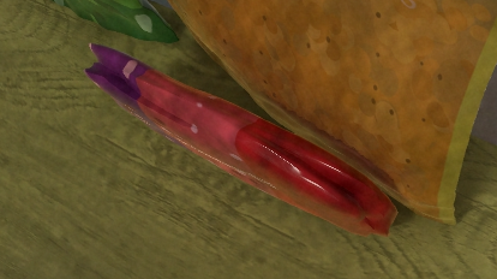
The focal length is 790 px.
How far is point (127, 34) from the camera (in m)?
0.456
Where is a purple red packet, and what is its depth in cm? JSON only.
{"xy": [309, 189], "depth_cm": 30.8}
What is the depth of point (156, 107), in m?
0.339
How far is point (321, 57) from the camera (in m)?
0.300
